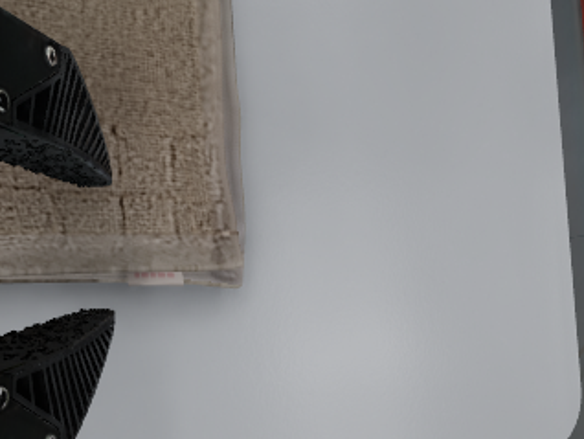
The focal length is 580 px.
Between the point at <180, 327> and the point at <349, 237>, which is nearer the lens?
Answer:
The point at <180, 327>
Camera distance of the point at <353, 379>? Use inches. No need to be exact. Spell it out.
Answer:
Thirteen inches
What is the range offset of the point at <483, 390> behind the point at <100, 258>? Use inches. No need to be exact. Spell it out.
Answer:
Six inches
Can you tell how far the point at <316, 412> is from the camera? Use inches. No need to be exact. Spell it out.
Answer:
Thirteen inches
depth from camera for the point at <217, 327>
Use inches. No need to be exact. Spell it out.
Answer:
Twelve inches
